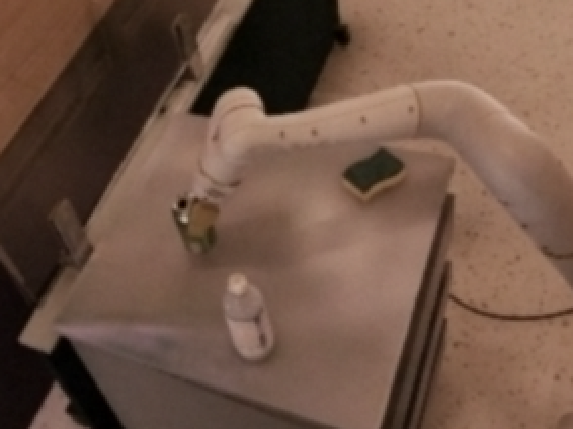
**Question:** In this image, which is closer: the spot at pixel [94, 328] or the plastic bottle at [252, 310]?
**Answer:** plastic bottle at [252, 310]

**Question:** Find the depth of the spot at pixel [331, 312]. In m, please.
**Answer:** 1.36

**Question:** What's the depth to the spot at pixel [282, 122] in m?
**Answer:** 1.16

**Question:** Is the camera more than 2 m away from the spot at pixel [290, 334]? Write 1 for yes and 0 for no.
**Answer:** 0

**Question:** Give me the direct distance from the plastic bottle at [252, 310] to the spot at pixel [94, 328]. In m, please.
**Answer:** 0.36

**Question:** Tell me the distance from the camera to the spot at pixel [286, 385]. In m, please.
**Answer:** 1.28

